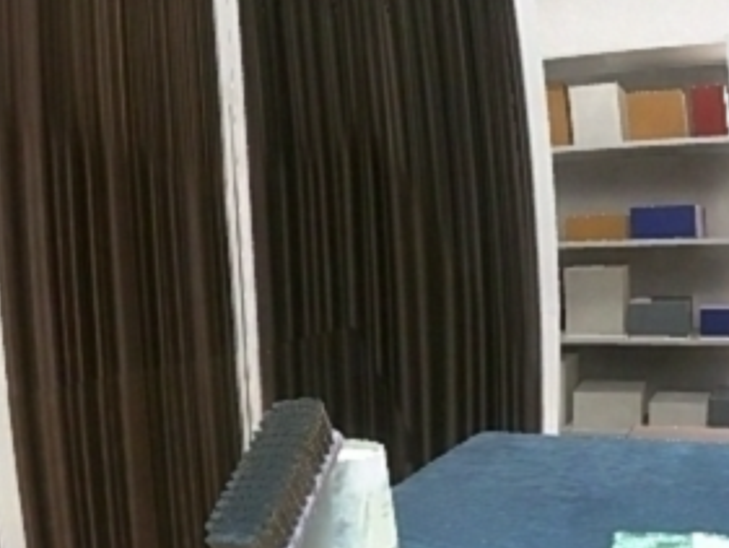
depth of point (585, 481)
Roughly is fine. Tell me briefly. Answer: About 73 cm.
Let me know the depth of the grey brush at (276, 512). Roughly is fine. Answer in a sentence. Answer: The depth is 35 cm.
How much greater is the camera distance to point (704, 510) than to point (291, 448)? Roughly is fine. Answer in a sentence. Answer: It's 24 cm deeper.
